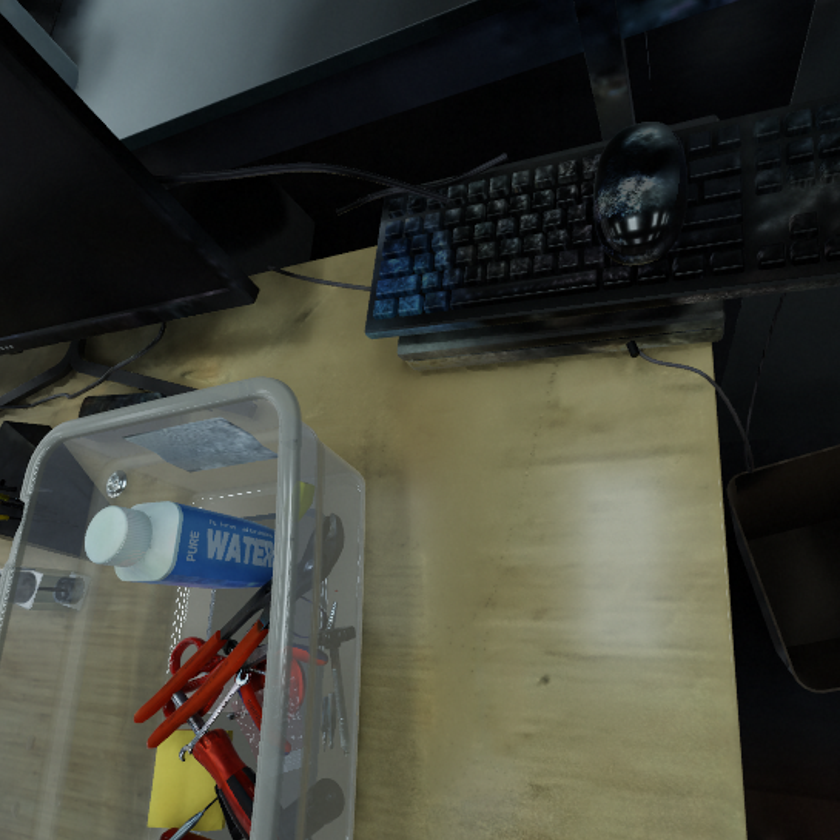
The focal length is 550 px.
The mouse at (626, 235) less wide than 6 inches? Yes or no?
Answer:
yes
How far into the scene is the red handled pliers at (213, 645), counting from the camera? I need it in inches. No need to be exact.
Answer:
19
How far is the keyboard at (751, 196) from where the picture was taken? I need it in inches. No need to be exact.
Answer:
15
